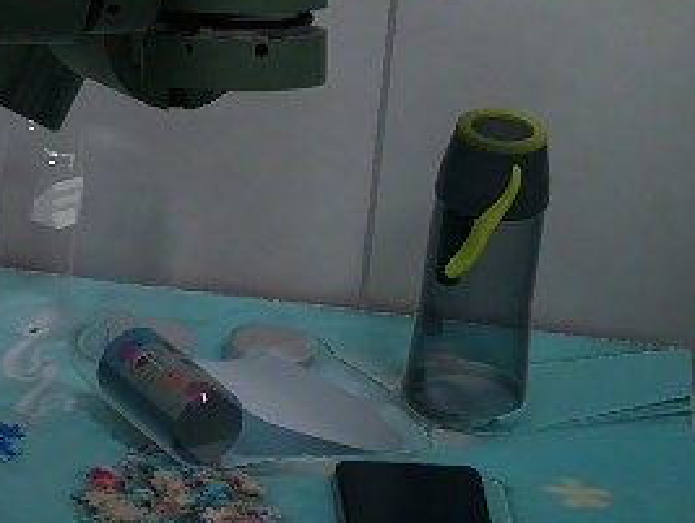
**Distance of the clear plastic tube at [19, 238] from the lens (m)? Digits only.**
3.1

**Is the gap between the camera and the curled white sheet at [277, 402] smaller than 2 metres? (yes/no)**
No.

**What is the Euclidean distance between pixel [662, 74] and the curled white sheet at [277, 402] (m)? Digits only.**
0.3

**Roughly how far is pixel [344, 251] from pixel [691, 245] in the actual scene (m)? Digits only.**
0.2

